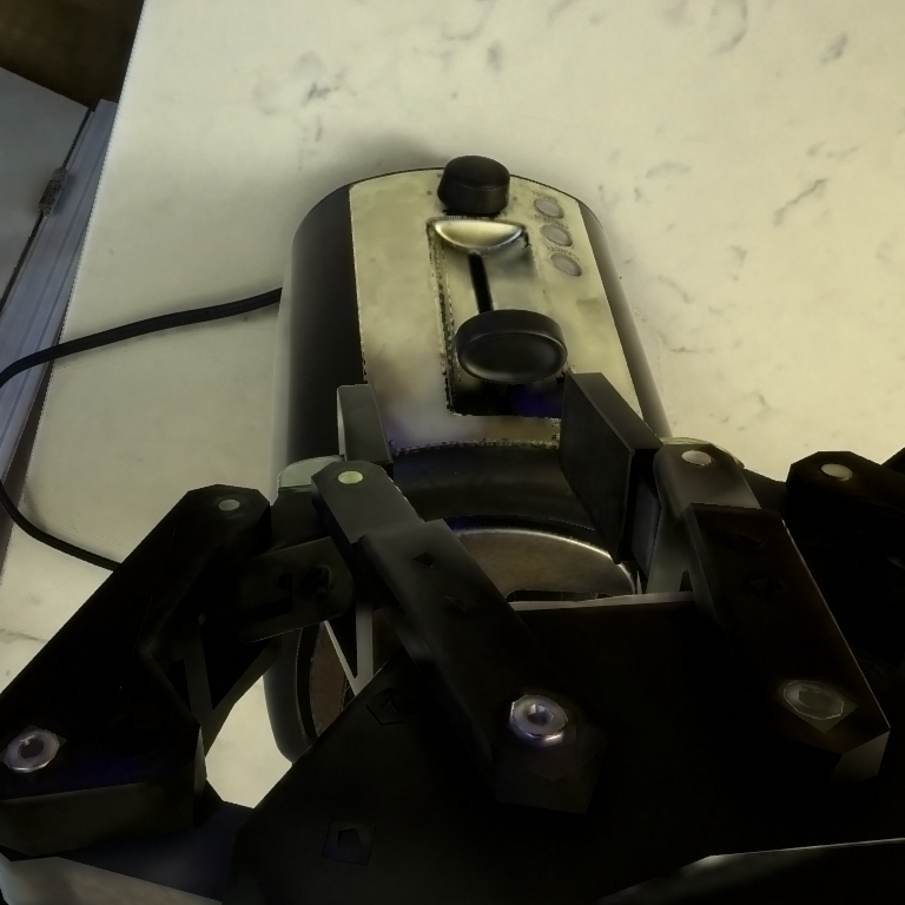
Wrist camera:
**What's the move from fingertips to point (561, 198), per gripper axis? Answer in a sentence.**
Go 80mm to the right, 8mm up and 210mm forward.

**if the hand moves 400mm straight ahead, does it still fall short of the toaster power cord located at (218, 314)**
No.

**L/R offset to the toaster power cord located at (218, 314) from the tips? Tell me briefly.**
Something like 75mm to the left.

